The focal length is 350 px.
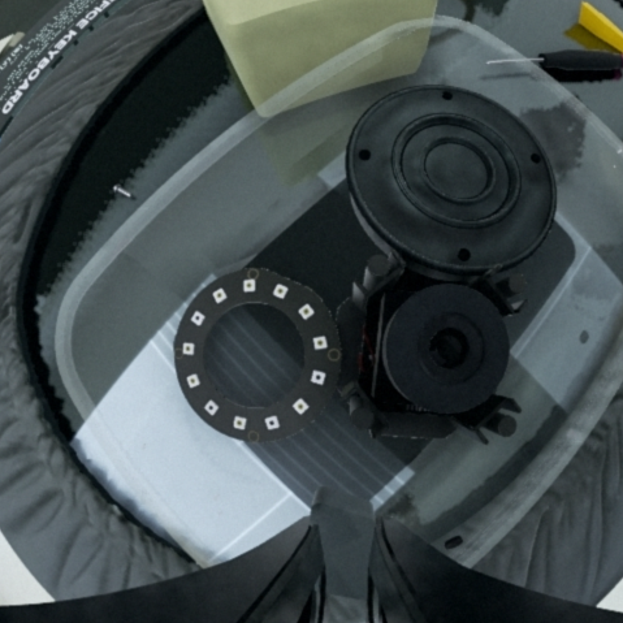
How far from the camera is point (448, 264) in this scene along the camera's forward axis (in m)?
0.09

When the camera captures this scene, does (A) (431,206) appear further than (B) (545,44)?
No

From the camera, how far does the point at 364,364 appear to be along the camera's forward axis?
3.97 inches

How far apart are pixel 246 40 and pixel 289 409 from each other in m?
0.12

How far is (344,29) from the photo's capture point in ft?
0.29

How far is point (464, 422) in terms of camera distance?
0.09 m

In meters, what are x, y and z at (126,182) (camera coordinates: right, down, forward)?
(-0.085, -0.057, 0.137)

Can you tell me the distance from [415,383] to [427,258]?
0.04 meters

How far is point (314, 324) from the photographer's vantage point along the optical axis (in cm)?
11.0

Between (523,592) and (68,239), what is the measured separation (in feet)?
0.62

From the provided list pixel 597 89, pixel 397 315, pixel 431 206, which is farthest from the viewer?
pixel 597 89

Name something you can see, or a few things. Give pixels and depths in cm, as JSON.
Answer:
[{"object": "black round led ring", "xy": [199, 325], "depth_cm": 11.4}, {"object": "yellow tapered holder", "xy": [600, 22], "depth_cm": 11.3}]

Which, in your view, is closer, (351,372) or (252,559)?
(252,559)

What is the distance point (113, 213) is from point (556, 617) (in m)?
0.17

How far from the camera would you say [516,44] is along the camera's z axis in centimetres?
12.8

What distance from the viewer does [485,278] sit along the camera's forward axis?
0.08 m

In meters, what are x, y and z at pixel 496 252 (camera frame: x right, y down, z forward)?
(0.054, -0.017, 0.092)

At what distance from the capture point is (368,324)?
0.10 m
